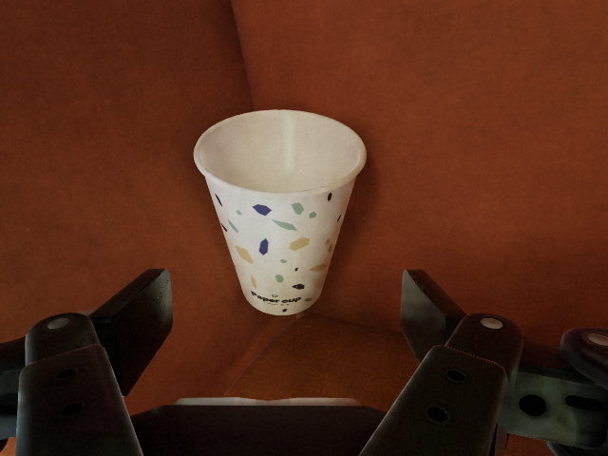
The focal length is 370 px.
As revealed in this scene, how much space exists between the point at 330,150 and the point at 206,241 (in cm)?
9.6

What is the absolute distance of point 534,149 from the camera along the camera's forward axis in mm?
169

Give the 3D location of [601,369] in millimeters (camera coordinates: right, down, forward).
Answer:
(53, 25, 65)

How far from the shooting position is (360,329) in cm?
27.1

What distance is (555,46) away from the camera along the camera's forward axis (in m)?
0.15

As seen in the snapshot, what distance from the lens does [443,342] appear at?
0.285ft

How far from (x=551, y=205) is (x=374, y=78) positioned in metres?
0.11

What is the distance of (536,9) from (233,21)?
171 millimetres

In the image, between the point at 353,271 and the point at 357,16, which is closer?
the point at 357,16

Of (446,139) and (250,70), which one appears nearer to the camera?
(446,139)

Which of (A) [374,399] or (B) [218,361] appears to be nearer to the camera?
(A) [374,399]

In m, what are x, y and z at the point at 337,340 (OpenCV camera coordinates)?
(0.024, 0.080, 0.260)

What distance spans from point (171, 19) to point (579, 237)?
23.4 centimetres

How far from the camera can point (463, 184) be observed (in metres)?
0.19

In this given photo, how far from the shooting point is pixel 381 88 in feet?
0.63

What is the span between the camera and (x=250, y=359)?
11.31 inches

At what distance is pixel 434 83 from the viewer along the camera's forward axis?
17.8 cm
